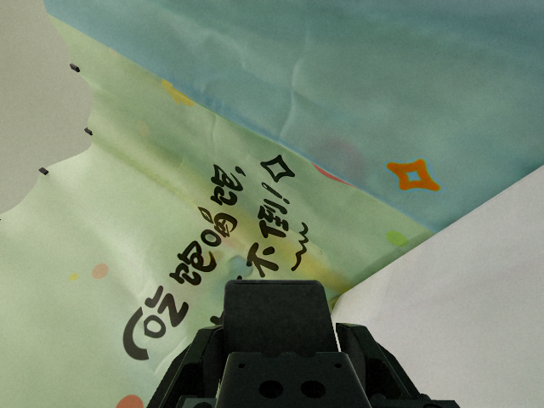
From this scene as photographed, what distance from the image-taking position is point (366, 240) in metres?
0.635

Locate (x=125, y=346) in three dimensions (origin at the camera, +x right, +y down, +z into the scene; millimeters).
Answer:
(-346, 336, 659)

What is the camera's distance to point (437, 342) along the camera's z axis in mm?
313

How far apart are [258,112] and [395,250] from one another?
412mm

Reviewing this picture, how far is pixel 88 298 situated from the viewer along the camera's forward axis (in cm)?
70.9

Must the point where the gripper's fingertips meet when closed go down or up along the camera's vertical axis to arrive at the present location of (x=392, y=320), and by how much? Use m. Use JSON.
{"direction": "down", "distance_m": 0.114}

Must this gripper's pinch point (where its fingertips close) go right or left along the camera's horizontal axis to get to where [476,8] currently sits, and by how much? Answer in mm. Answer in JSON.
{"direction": "right", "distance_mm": 186}

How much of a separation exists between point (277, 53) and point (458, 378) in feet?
1.444

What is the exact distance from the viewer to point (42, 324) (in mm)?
673

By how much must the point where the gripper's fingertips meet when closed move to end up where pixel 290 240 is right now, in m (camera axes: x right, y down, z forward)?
(0.049, 0.040, 0.670)

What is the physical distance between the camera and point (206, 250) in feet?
2.712

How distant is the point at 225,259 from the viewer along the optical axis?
836mm

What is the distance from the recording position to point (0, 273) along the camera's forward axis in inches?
28.65

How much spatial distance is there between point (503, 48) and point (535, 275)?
0.752ft

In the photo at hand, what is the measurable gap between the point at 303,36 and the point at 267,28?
0.179 feet

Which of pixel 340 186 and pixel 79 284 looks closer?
pixel 340 186

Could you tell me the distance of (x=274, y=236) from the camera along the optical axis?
83.2 cm

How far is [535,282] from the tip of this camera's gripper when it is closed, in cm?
23.5

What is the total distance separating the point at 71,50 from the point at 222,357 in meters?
0.892

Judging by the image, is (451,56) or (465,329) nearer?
(465,329)

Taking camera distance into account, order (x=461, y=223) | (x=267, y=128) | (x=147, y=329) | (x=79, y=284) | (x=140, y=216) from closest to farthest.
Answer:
(x=461, y=223) → (x=267, y=128) → (x=147, y=329) → (x=79, y=284) → (x=140, y=216)

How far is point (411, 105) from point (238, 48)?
0.276 metres

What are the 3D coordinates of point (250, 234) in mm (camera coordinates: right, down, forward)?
(-63, 88, 815)

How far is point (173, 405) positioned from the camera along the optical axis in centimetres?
9.2

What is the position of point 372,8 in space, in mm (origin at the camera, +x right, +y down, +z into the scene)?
(107, -209, 298)

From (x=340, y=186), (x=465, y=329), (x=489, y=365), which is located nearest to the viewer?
(x=489, y=365)
